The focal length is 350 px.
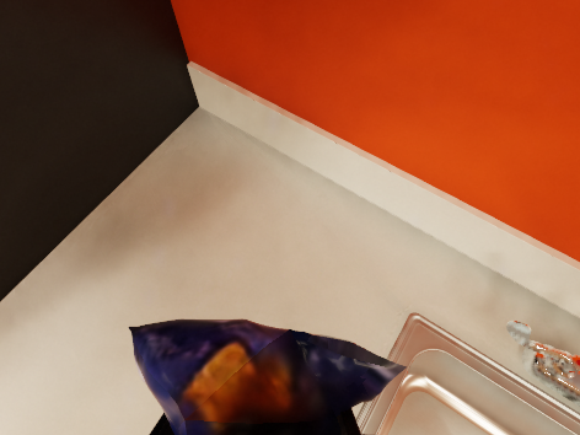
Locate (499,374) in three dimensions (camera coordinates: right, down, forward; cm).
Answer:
(28.8, 21.6, 48.5)

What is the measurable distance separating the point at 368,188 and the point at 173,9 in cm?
40.6

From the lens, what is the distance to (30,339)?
502 millimetres

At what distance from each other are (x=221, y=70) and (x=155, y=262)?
33.0cm

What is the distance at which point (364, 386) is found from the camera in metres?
0.152

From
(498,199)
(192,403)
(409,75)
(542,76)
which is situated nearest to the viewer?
(192,403)

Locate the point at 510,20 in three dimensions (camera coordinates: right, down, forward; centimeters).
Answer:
(18.1, -16.2, 29.0)

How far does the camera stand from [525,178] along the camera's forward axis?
0.402 metres

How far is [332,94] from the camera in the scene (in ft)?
1.549

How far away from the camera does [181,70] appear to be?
0.604m

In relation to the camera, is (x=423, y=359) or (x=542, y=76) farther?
(x=423, y=359)

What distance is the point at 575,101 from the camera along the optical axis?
1.016 ft

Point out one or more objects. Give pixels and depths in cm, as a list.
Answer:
- blue snack bag (294,382): 14.8 cm

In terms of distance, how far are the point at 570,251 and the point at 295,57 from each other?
1.414ft

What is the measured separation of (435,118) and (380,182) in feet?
0.499

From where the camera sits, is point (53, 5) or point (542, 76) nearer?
point (542, 76)

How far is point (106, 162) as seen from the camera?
566mm

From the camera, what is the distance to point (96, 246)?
0.564 meters
